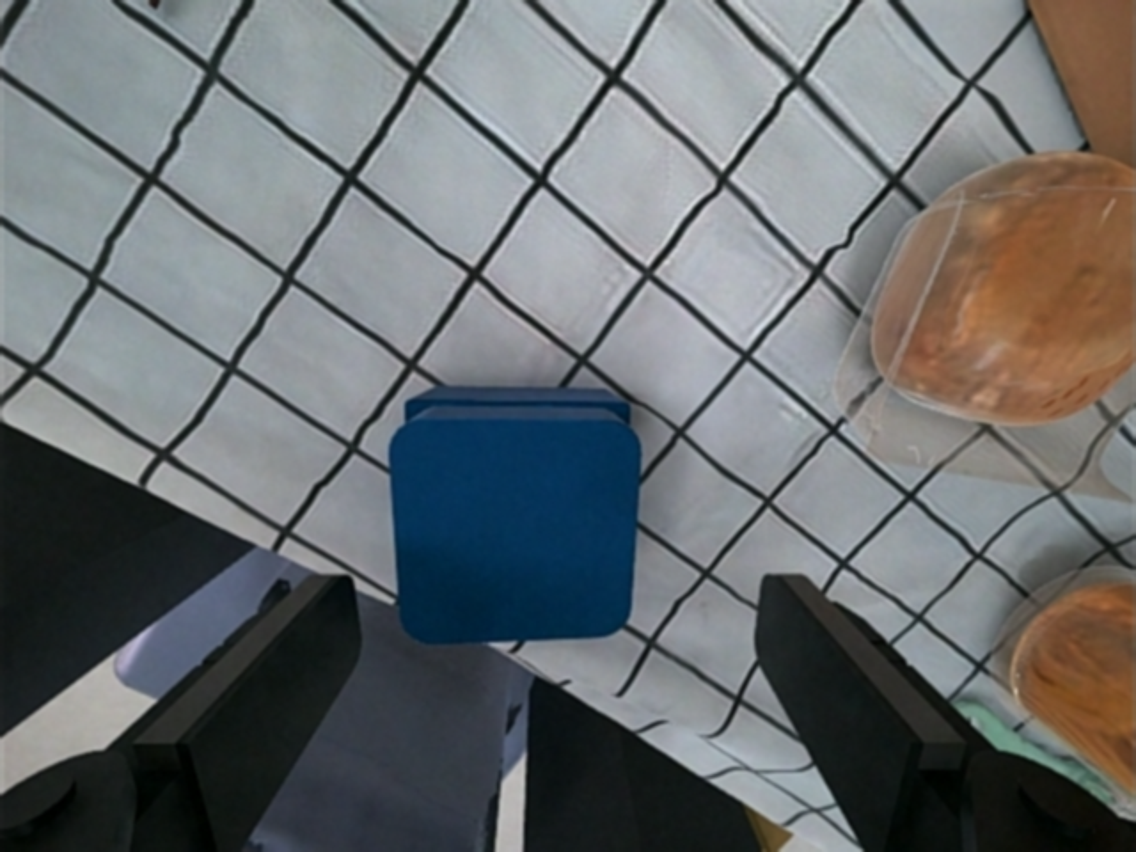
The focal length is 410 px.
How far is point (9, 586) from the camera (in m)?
0.18
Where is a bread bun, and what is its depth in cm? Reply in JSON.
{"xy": [1049, 355], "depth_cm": 10.9}
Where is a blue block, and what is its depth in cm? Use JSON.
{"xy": [520, 478], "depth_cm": 9.9}
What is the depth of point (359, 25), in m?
0.12
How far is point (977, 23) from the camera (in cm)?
13.4
